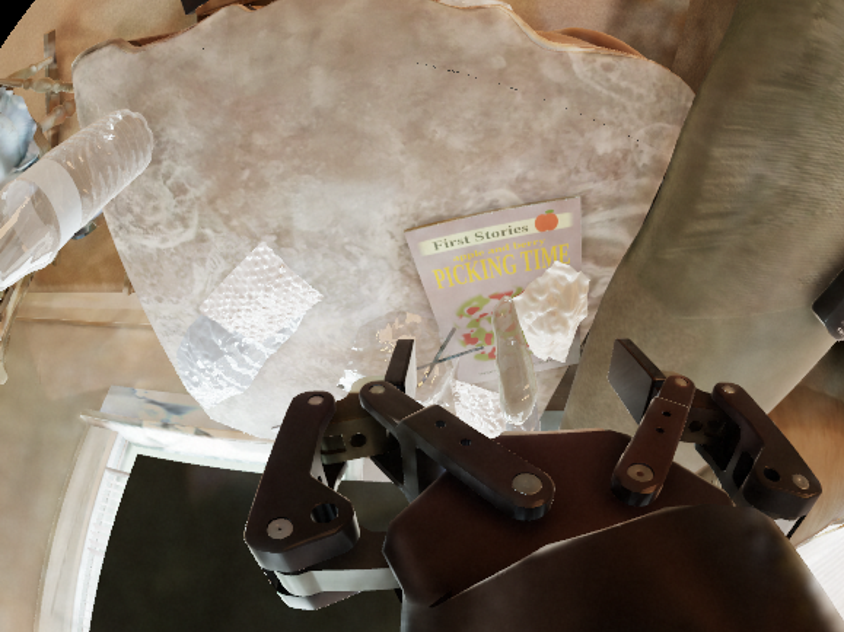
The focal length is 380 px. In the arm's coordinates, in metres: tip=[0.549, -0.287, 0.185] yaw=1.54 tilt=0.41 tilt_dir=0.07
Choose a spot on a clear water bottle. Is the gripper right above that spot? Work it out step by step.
Clear water bottle: at (127, 147)
Where the gripper would land: (476, 184)
Error right in the picture ≈ -0.267 m
Error up in the picture ≈ 0.086 m
Picture right, in the arm's axes = (cos(yaw), sin(yaw)) = (cos(1.54), sin(1.54)) = (0.031, 1.000)
Picture up, in the arm's axes = (-sin(yaw), cos(yaw)) = (-1.000, 0.031)
Move = error right × picture right + error up × picture up = -0.267 × (0.031, 1.000) + 0.086 × (-1.000, 0.031) = (-0.094, -0.264) m
Goal = tip + move = (0.549, -0.287) + (-0.094, -0.264) = (0.455, -0.551) m
Distance to move = √((-0.094)² + (-0.264)²) = 0.280 m
Lined up (within 0.02 m)? 0.280 ≥ 0.02, so no
